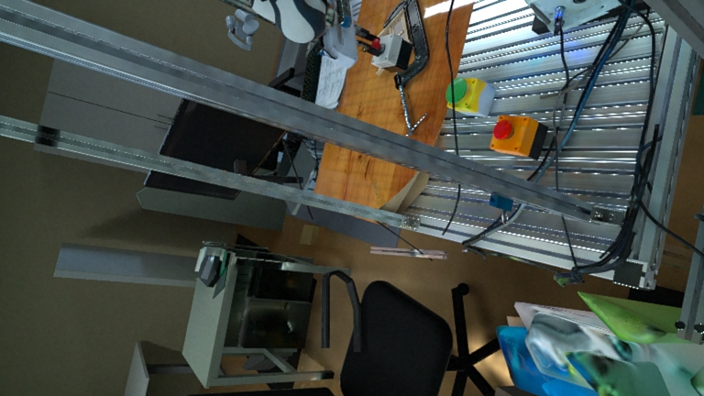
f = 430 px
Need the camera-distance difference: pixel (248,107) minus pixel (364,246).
-85.0 inches.
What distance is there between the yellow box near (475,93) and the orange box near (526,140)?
7.3 inches.
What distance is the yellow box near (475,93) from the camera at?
37.1 inches.
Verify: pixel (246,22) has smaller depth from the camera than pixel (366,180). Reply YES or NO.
NO.
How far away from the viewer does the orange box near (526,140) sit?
32.1 inches.
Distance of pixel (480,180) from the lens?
22.2 inches.
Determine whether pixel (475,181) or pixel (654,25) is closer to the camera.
Pixel (475,181).
